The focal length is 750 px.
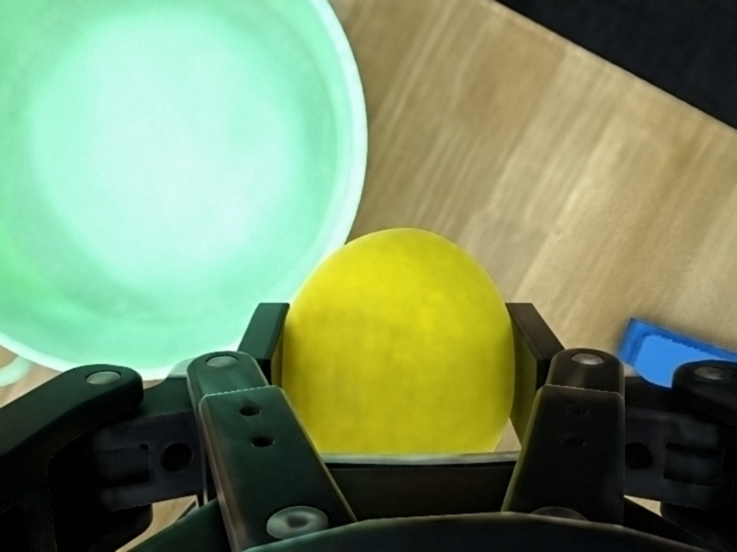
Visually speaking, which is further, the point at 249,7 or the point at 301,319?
the point at 249,7

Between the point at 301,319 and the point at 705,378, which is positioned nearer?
the point at 705,378

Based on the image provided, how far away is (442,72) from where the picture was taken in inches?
11.12

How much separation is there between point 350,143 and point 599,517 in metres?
0.180

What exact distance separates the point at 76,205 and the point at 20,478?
208 millimetres

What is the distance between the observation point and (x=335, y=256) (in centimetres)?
15.7

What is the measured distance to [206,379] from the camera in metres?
0.118

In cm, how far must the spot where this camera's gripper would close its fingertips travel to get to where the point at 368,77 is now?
14.2

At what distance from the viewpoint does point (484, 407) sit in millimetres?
143

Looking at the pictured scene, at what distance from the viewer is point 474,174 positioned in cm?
28.6

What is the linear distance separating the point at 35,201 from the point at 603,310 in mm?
224

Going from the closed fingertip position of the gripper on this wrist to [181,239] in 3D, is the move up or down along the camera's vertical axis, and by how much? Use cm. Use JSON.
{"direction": "up", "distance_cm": 3.0}

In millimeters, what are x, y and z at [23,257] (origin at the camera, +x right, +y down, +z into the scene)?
(-129, -7, 279)

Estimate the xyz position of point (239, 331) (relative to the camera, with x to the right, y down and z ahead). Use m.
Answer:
(-0.043, 0.018, 0.249)

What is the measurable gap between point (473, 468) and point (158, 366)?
16.4 centimetres

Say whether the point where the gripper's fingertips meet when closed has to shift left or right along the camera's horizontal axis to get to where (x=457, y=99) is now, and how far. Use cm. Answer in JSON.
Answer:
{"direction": "right", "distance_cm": 2.8}

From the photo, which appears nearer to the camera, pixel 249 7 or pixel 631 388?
pixel 631 388

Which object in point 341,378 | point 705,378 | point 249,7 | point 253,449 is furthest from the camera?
point 249,7

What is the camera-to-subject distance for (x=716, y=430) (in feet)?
0.382

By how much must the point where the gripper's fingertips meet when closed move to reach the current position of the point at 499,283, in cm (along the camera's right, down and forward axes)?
(4.5, -1.3, 11.5)

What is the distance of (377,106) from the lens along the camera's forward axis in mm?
284

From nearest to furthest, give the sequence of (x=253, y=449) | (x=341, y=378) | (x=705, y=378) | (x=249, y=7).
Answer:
(x=253, y=449) → (x=705, y=378) → (x=341, y=378) → (x=249, y=7)

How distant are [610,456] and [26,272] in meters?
0.244

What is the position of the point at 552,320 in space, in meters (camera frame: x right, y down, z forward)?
(0.072, 0.017, 0.292)

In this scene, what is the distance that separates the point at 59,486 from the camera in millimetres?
116

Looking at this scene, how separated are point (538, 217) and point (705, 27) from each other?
0.880m

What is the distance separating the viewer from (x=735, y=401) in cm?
11.1
